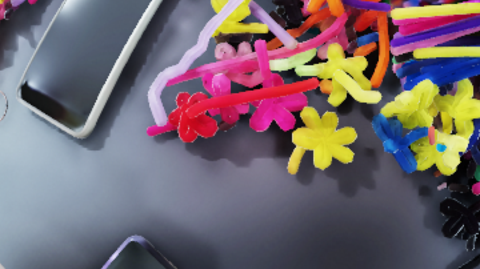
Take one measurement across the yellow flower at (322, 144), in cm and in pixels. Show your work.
Real size ≈ 3.5 cm
Endpoints: (320, 168), (327, 111)
Apparent size = √((327 − 320)² + (168 − 111)²) = 57 px
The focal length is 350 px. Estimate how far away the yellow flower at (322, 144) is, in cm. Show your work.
Depth = focal length × real size ÷ apparent size = 350 × 3.5 ÷ 57 = 21.5 cm
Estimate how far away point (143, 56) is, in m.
0.236
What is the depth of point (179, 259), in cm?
21.1
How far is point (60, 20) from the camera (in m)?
0.230
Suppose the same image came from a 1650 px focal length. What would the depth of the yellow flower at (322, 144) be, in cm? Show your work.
Depth = focal length × real size ÷ apparent size = 1650 × 3.5 ÷ 57 = 101.3 cm
